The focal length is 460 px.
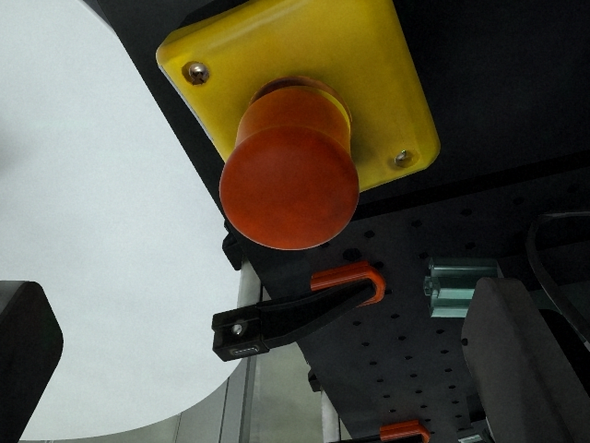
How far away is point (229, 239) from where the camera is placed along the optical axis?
13.07 inches

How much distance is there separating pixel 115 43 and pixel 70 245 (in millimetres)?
237

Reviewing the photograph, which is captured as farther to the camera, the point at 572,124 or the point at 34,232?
the point at 34,232

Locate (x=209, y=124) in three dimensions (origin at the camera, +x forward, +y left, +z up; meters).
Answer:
(0.157, 0.029, 0.033)

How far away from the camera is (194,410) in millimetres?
1540

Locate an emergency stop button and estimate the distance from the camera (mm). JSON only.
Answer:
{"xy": [316, 185], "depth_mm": 113}

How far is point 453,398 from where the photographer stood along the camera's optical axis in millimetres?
365

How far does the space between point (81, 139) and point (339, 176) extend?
350mm

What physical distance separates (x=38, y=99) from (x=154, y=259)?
0.197 m

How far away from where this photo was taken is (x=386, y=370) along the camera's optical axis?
1.112ft

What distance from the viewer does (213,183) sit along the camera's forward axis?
0.793 ft

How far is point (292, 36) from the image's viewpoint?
0.132 metres

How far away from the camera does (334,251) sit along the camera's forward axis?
0.257 meters

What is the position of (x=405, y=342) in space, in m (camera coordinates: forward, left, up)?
(0.315, -0.076, -0.083)

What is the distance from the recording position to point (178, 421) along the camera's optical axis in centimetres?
152.6

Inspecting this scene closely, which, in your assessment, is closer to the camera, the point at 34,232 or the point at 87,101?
the point at 87,101

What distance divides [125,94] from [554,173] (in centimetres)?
31.0

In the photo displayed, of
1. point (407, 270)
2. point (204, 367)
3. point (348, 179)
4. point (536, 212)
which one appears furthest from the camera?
point (204, 367)
